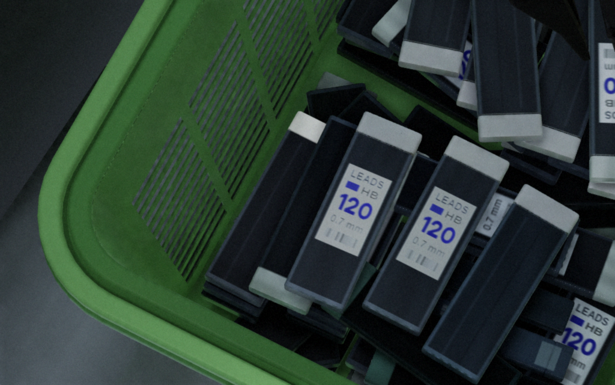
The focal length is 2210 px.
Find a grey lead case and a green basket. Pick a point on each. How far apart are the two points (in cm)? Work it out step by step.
Grey lead case: at (343, 227), depth: about 110.3 cm
Green basket: at (144, 114), depth: about 97.9 cm
Difference across the image: about 10.4 cm
Depth difference = 110.3 - 97.9 = 12.4 cm
Total distance = sqrt(difference across the image^2 + depth difference^2) = sqrt(10.4^2 + 12.4^2) = 16.2 cm
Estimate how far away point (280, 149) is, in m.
1.132
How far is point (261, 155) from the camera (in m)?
1.175
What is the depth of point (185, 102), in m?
1.024
